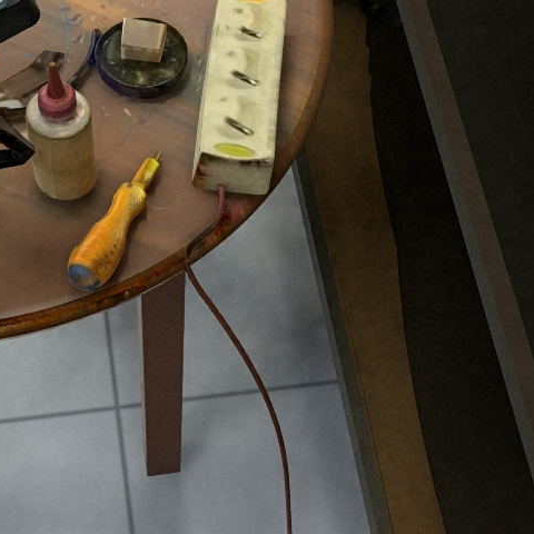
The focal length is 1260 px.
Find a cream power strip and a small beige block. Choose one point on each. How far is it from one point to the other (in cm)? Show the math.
Cream power strip: pixel (247, 83), depth ≈ 89.0 cm
Small beige block: pixel (146, 48), depth ≈ 90.7 cm
Gap across the image ≈ 7.8 cm
Depth gap = 90.7 - 89.0 = 1.7 cm
Straight-line distance = sqrt(gap across the image^2 + depth gap^2) = sqrt(7.8^2 + 1.7^2) = 8.0 cm
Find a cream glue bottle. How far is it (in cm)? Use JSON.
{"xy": [77, 176], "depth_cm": 84.8}
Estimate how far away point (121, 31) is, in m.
0.94
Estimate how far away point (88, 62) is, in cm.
92.8
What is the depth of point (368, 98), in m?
1.38
